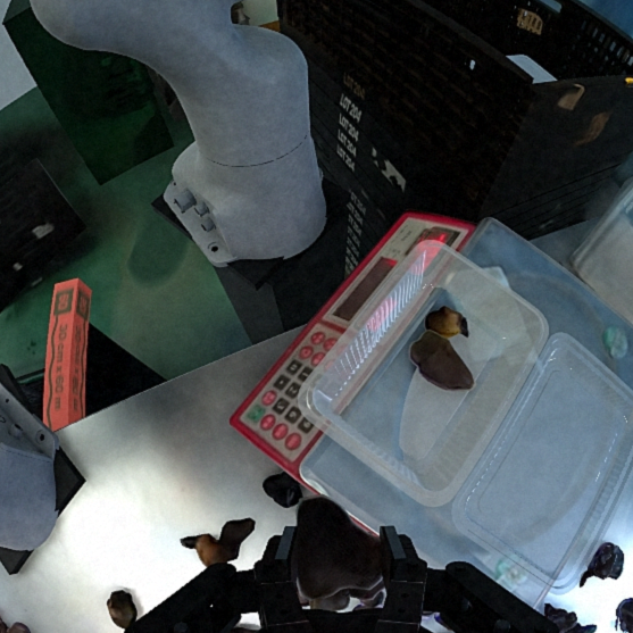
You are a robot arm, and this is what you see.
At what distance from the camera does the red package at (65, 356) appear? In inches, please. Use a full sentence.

The red package at (65, 356) lies at roughly 24.6 inches from the camera.

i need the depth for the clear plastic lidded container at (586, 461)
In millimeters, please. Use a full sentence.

From where the picture was taken, the clear plastic lidded container at (586, 461) is about 252 millimeters away.

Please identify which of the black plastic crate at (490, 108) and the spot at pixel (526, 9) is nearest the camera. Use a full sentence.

Between the black plastic crate at (490, 108) and the spot at pixel (526, 9), the one closer to the camera is the black plastic crate at (490, 108).

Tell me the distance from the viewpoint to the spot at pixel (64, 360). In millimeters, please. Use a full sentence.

From the viewpoint of this photo, the spot at pixel (64, 360) is 621 millimeters away.

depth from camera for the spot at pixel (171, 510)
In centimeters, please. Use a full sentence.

The distance between the lens and the spot at pixel (171, 510) is 36.0 centimeters.

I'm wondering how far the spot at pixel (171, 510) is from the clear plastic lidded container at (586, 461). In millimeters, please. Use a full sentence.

The segment joining the clear plastic lidded container at (586, 461) and the spot at pixel (171, 510) has a length of 387 millimeters.

